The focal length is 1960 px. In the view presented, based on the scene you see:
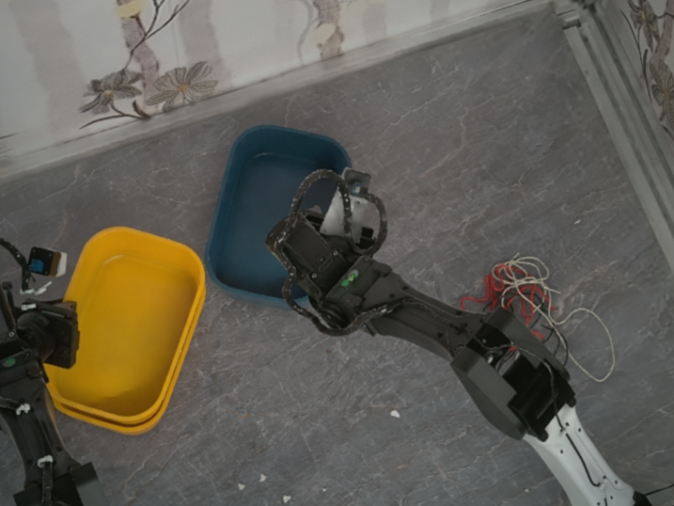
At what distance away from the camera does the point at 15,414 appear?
2.18 metres

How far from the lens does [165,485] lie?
2.51m

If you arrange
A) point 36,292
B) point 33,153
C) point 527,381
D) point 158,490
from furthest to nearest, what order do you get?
point 33,153 → point 158,490 → point 36,292 → point 527,381

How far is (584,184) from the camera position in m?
2.67

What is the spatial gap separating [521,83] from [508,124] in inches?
2.60

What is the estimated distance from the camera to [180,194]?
264.9 cm

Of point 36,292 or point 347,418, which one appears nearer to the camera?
point 36,292

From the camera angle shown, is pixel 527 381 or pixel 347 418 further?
pixel 347 418

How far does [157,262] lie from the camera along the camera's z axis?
8.384 ft

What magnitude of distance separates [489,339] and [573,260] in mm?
467

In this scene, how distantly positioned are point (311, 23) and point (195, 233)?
0.33m

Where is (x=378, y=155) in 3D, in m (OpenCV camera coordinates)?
(0.057, -0.133, 2.677)

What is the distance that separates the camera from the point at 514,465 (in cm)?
253.2

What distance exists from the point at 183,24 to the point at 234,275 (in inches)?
13.34

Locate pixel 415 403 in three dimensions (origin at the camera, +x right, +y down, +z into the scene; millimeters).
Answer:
(102, 196, 2557)

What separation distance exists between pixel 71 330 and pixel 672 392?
0.79 metres

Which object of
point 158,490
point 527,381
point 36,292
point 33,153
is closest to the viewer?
point 527,381

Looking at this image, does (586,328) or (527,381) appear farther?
(586,328)

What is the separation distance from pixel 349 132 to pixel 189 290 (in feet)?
1.09

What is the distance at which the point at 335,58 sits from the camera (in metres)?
2.75

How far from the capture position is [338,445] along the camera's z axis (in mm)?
2534

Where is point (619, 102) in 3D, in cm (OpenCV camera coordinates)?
(39.5, -20.9, 273.1)

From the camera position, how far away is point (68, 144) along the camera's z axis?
2689mm
